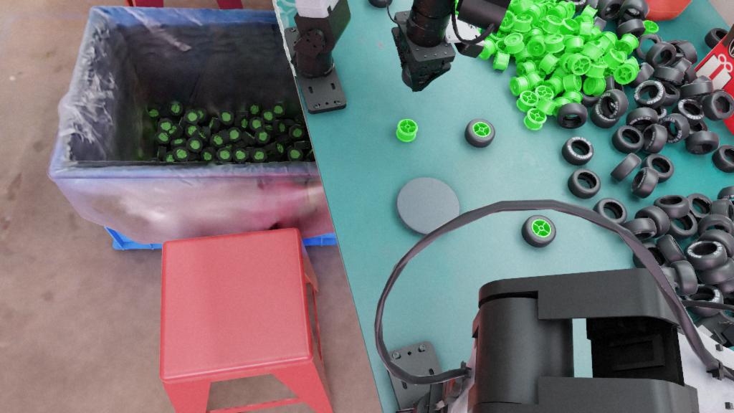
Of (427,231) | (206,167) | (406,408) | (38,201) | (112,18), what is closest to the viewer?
(406,408)

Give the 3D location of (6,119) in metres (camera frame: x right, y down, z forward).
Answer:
(-1.145, -0.276, 1.654)

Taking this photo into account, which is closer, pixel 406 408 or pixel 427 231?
pixel 406 408

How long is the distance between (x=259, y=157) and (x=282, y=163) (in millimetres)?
431

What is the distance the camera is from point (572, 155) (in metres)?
0.879

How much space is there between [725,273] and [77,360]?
55.90 inches

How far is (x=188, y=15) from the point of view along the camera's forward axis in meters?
1.360

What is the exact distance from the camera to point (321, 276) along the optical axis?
1501 mm

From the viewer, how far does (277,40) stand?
1.436 m

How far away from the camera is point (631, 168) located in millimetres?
846

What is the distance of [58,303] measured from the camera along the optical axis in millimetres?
1398

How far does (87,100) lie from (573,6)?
42.88 inches

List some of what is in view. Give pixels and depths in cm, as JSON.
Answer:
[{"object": "red plastic stool", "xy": [248, 324], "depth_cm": 95.8}, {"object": "wheels", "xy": [192, 145], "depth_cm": 156.9}]

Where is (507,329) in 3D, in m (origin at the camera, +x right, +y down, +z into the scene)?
(0.090, 0.079, 0.333)

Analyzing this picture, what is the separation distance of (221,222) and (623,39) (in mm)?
911

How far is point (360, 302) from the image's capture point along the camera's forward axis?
747mm

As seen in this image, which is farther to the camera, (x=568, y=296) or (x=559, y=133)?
(x=559, y=133)

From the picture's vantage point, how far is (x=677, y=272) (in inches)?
29.81
